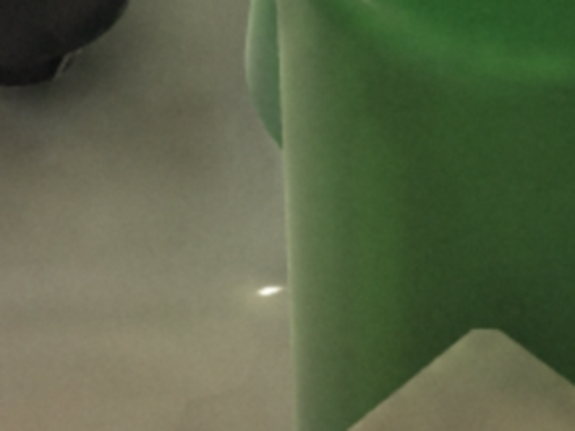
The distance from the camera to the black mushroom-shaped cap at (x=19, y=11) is 1005 mm.
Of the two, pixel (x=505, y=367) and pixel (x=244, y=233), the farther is pixel (x=244, y=233).
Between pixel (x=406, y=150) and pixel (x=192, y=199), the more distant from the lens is pixel (x=192, y=199).
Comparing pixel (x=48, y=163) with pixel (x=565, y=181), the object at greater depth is pixel (x=48, y=163).
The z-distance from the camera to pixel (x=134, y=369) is 979 mm.
